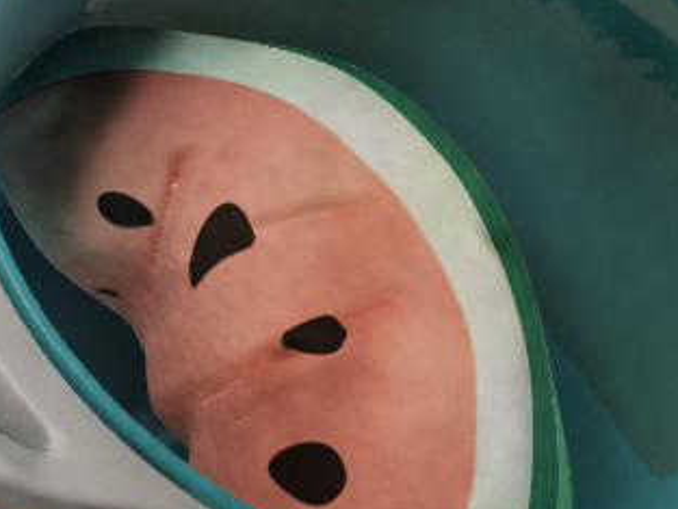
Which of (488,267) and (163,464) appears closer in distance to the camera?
(163,464)

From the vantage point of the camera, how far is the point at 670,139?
41.2 cm

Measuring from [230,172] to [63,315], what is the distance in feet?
0.154

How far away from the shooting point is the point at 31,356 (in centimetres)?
33.2

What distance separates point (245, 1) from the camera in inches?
16.58

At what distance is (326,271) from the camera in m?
0.397

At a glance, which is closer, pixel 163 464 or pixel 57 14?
pixel 163 464

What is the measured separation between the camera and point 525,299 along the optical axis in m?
0.401

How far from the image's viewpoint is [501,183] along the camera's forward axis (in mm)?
436

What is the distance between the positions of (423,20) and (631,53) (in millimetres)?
30

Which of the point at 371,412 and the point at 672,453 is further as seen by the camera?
the point at 672,453

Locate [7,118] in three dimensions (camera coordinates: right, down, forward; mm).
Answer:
(-44, -18, 407)

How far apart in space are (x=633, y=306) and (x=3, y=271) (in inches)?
4.61

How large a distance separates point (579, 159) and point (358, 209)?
40mm

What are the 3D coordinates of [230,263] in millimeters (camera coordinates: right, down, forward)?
(-14, 1, 398)

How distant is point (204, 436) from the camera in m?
0.403

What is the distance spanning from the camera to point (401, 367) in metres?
0.388
